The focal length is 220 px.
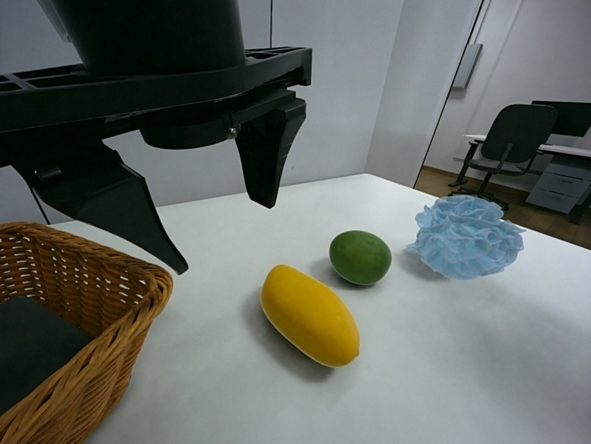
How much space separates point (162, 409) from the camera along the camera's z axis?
16.4 cm

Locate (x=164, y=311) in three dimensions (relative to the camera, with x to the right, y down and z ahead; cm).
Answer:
(-14.0, 9.5, 23.7)

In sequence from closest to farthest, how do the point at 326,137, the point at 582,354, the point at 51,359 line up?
the point at 51,359, the point at 582,354, the point at 326,137

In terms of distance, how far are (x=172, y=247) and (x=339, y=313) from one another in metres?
0.144

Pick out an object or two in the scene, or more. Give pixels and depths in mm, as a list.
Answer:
- green lime [373, 263]: 269 mm
- light blue bath puff [449, 243]: 287 mm
- brown wicker basket [96, 366]: 106 mm
- yellow mango [337, 346]: 173 mm

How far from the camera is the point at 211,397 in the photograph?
0.173 meters

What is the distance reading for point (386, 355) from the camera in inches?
8.44

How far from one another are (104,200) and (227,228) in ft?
1.094

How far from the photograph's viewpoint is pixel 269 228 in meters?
0.406

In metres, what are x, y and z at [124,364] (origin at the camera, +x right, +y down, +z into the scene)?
(-0.114, 0.095, 0.147)

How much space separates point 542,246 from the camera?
0.431 m

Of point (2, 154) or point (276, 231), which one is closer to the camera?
point (2, 154)

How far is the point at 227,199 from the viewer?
50.4 centimetres

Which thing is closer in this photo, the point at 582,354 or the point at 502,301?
the point at 582,354

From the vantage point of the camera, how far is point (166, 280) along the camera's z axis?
155 millimetres

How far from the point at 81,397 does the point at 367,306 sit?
0.815 ft

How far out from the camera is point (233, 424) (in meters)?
0.160

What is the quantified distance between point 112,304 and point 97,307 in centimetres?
2.2
